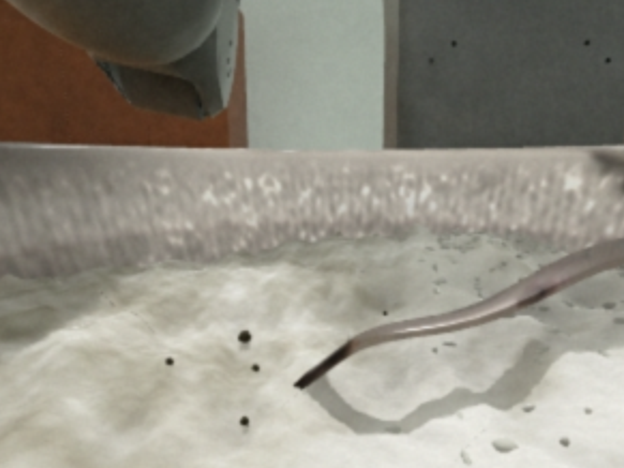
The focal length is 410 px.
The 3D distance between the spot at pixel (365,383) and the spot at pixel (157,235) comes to 7.5 cm.
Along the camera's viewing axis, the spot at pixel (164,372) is 6.5 cm out.
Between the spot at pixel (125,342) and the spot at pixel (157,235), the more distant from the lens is the spot at pixel (157,235).
